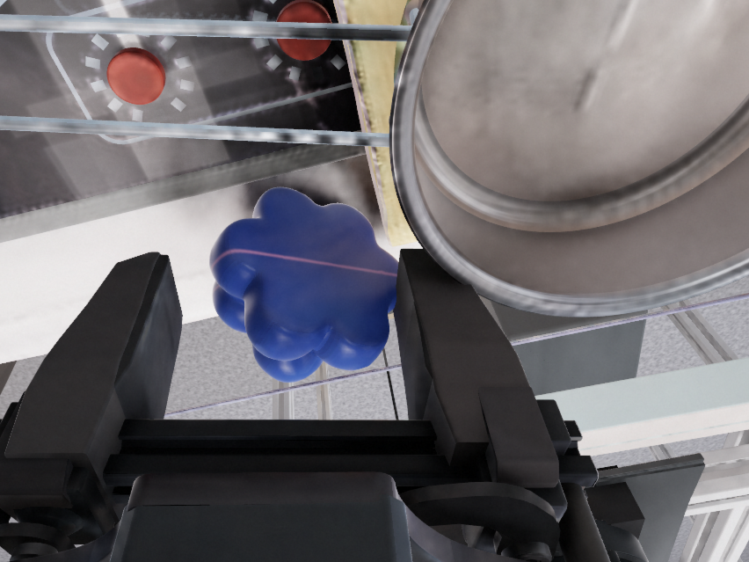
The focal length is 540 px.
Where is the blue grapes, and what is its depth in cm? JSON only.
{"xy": [307, 294], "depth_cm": 11.4}
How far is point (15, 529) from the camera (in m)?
0.079
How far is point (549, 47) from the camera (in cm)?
11.0
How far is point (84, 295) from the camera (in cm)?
15.9
